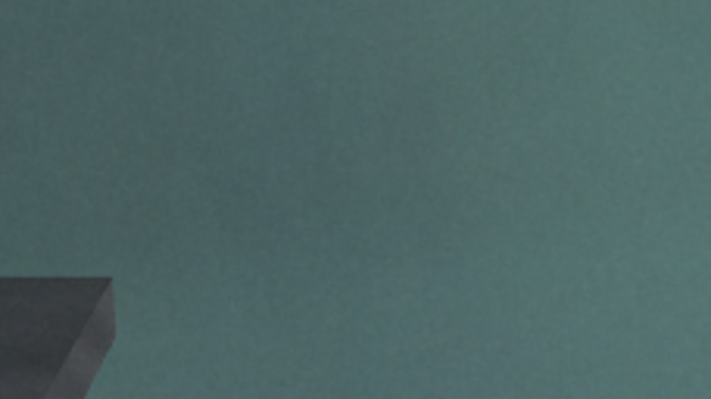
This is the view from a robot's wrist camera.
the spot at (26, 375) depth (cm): 7.5
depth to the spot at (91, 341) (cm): 8.2
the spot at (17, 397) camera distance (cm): 7.3
